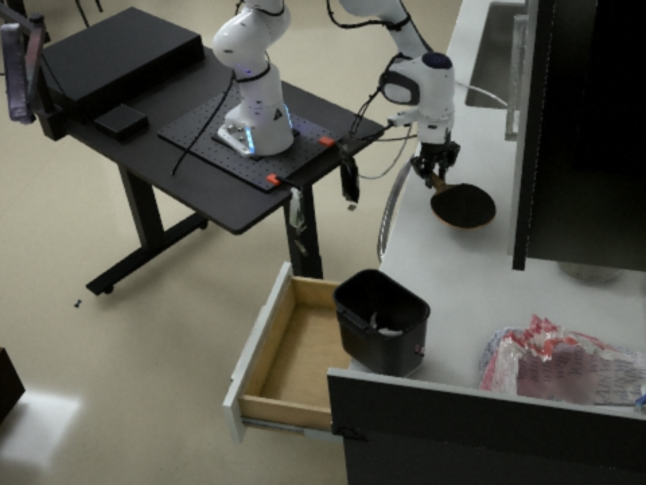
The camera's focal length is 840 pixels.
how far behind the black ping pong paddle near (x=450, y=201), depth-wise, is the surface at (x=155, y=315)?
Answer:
By about 1.10 m.
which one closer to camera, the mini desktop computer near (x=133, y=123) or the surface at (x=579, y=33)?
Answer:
the surface at (x=579, y=33)
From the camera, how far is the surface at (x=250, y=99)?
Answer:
Estimated at 2.21 m.
